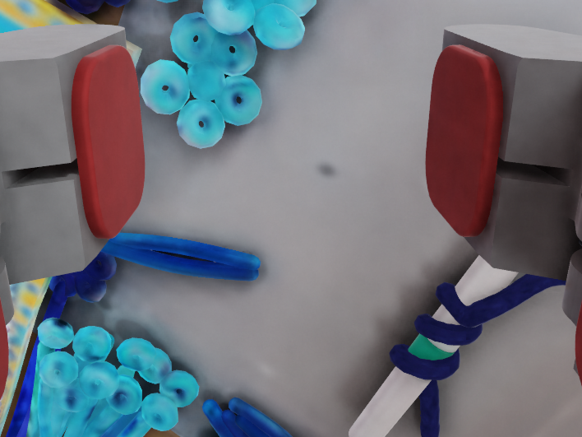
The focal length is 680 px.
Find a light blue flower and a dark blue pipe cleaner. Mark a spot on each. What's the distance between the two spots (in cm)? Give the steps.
Light blue flower: at (206, 70), depth ≈ 20.9 cm
Dark blue pipe cleaner: at (530, 286), depth ≈ 19.9 cm
Offset in the image plane ≈ 11.6 cm
Depth offset = 20.9 - 19.9 = 1.0 cm
Distance = √(offset in the image plane² + depth offset²) = √(11.6² + 1.0²) = 11.6 cm
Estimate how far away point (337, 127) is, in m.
0.217
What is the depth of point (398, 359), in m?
0.219
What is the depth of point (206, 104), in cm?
21.3
